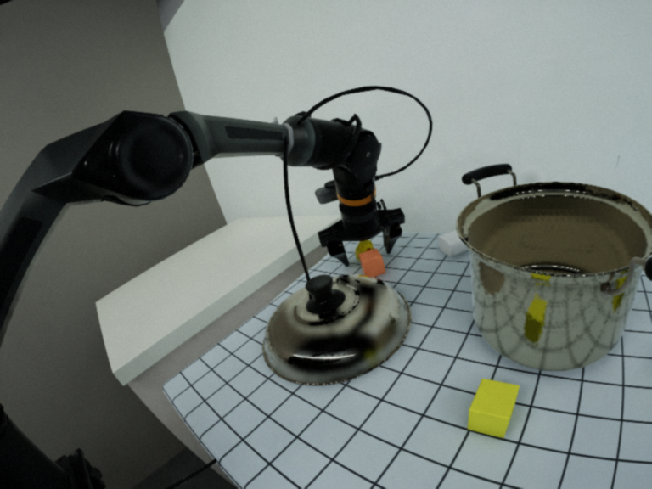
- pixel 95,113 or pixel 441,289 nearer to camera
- pixel 441,289
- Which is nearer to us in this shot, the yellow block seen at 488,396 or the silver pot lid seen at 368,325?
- the yellow block
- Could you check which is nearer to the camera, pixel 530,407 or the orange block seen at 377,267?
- pixel 530,407
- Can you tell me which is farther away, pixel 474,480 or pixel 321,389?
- pixel 321,389
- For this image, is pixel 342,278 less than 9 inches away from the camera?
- no
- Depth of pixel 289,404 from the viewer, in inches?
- 11.3 inches
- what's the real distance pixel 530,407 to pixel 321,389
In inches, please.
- 8.4 inches
